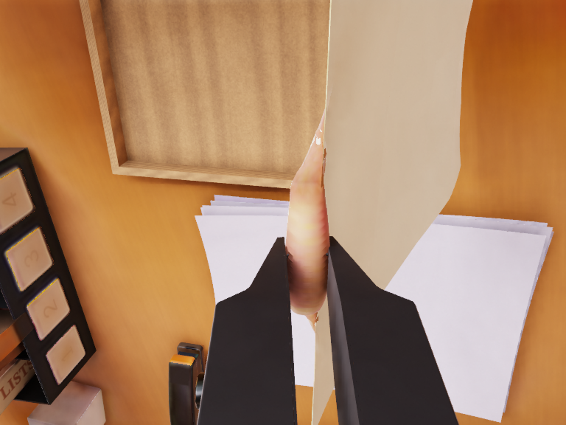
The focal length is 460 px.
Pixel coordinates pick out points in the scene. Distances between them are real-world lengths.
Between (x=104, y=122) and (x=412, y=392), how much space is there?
409 millimetres

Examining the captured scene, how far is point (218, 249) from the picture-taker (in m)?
0.457

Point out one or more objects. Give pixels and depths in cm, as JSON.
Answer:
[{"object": "wooden tray wall", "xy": [94, 44], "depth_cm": 38.2}, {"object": "paper sheets", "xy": [227, 197], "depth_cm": 43.5}]

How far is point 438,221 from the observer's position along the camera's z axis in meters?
0.395

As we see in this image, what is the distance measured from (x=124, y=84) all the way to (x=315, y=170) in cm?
35.7

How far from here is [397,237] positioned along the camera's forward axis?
0.221m

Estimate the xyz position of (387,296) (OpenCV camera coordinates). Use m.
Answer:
(0.018, 0.015, 0.080)

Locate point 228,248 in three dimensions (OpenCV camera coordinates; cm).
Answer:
(-5.4, 3.5, 45.4)

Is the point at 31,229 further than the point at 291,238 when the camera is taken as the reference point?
Yes

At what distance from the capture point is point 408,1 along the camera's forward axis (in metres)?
0.151

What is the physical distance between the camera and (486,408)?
0.459 meters

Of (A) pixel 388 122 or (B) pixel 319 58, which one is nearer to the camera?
(A) pixel 388 122

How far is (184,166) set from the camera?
1.418 feet

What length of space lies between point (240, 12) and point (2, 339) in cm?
37.8

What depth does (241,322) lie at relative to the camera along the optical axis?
73mm

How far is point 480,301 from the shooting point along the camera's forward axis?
418 millimetres

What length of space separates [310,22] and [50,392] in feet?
1.580
